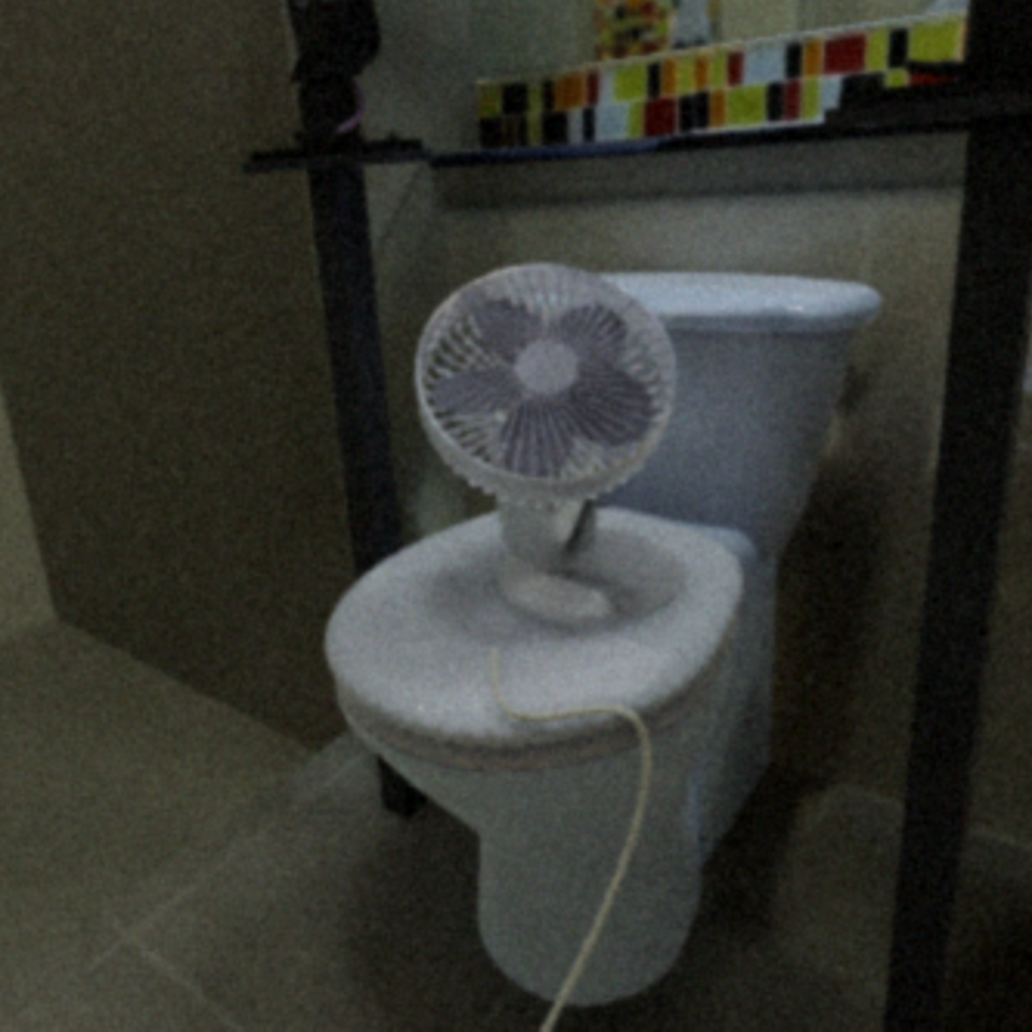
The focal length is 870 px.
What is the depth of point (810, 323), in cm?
84.3
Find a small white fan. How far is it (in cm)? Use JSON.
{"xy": [546, 413], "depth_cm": 69.4}
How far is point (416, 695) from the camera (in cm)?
66.6
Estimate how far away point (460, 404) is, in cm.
70.9
